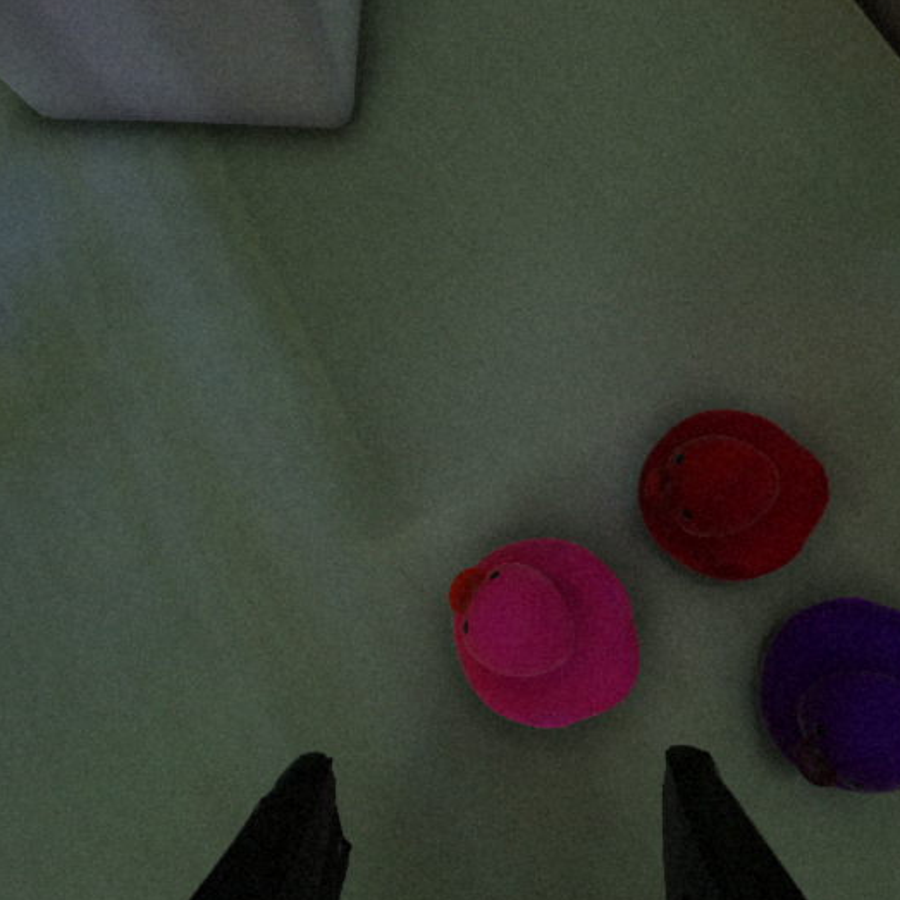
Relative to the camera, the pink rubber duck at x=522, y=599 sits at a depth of 17.5 centimeters.
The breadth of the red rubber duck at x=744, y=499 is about 5.0 centimeters.
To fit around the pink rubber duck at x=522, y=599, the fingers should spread 4.8 centimeters.
